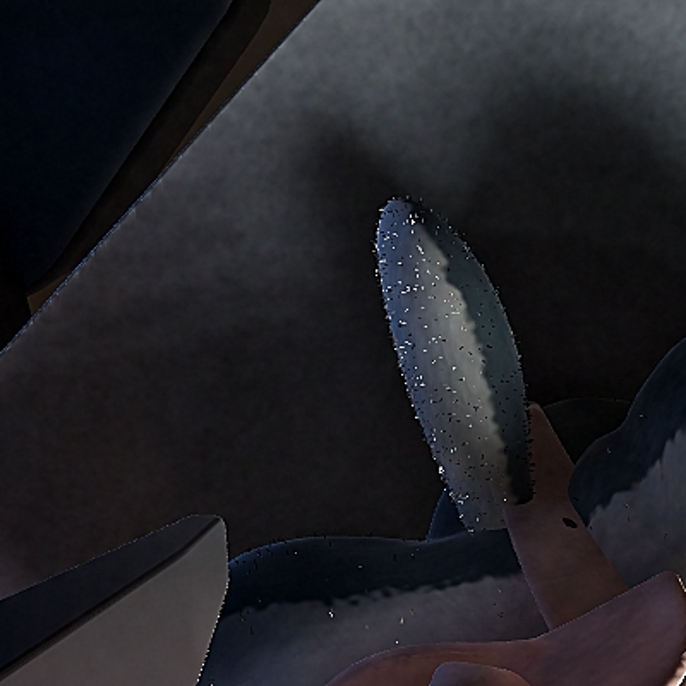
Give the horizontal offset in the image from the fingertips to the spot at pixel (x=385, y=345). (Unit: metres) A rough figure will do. 0.03 metres left.
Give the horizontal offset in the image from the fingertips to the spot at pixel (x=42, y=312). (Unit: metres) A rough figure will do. 0.11 metres left.
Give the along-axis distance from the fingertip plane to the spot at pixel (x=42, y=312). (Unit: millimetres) 91 millimetres.
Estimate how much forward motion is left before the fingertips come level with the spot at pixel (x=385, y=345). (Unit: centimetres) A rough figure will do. 10 centimetres.
